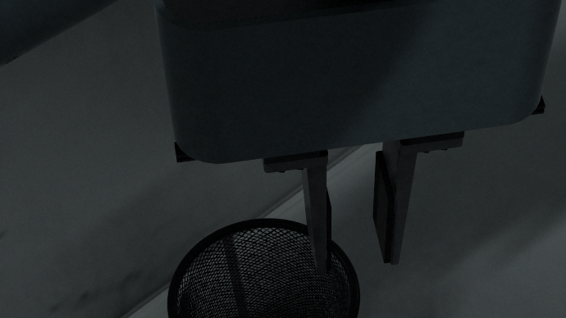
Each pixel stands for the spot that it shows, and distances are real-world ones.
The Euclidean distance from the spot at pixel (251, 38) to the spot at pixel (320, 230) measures 14.5 centimeters.
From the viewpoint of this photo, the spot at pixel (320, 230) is 67.5 centimeters away.
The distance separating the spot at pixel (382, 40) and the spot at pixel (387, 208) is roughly 12.4 centimeters.
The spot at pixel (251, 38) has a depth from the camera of 55.6 centimeters.
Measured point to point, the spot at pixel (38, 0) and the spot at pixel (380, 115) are 23.6 centimeters apart.
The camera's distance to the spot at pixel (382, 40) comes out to 56.8 centimeters.
